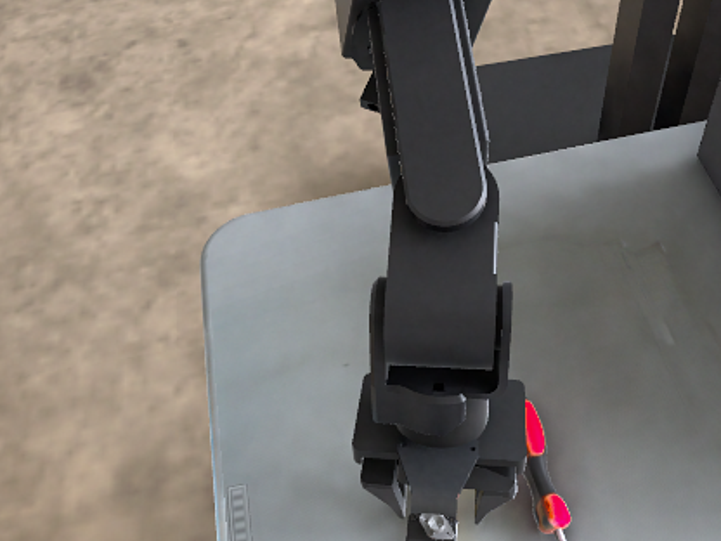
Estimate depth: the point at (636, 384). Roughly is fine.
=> 2 ft
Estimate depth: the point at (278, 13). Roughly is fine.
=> 7 ft
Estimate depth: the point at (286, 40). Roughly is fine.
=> 7 ft
